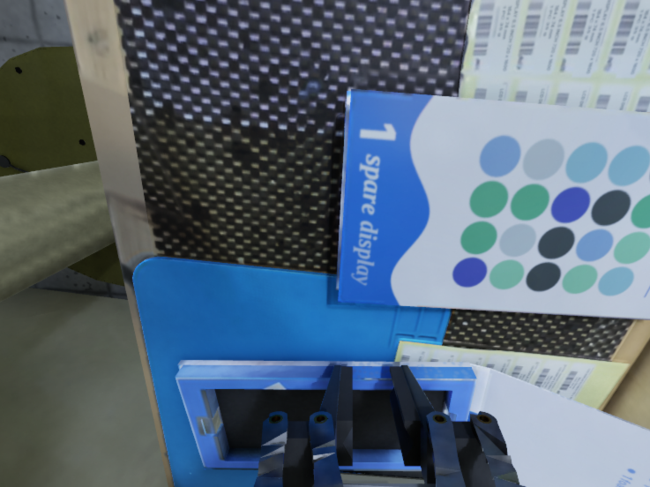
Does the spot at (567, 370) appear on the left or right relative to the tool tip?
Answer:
right
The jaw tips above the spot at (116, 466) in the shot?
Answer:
yes
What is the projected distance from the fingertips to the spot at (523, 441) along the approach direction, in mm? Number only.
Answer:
19
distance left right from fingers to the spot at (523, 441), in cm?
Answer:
11.1 to the right
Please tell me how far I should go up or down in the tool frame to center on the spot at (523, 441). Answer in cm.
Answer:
5.2 down
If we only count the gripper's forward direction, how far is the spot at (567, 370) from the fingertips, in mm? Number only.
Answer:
29
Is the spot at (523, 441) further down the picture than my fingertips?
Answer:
yes
